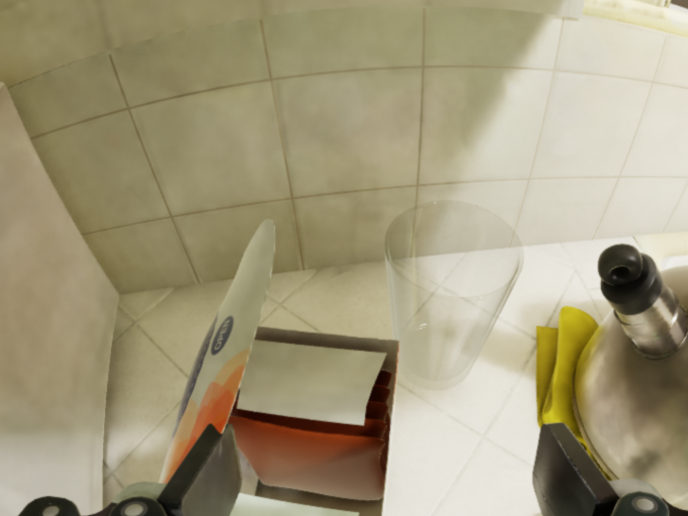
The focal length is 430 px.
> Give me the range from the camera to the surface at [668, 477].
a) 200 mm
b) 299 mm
a
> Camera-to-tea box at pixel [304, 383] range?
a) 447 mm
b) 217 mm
b
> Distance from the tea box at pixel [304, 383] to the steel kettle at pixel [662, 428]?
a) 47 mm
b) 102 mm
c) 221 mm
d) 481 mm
c
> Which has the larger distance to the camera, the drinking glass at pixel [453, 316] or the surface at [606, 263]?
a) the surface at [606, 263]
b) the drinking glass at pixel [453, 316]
b
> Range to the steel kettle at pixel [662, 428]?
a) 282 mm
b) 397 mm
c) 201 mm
c
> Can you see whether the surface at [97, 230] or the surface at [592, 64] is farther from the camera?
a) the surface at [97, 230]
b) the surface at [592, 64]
a
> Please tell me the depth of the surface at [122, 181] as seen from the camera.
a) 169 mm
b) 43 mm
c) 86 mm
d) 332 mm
d
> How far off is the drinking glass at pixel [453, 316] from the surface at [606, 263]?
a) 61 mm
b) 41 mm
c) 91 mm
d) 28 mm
c
